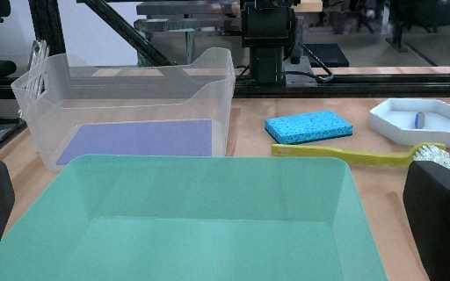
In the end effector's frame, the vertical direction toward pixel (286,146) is down.
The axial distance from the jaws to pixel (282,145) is 39.9 centimetres.
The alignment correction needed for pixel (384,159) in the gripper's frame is 18.3 centimetres right and 18.6 centimetres down.
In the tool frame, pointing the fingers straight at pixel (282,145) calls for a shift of 7.4 centimetres right and 19.0 centimetres down.
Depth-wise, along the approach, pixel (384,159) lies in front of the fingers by 35.5 centimetres.
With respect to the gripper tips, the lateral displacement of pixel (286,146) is 7.8 centimetres right.
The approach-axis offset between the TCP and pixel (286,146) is 39.5 centimetres.
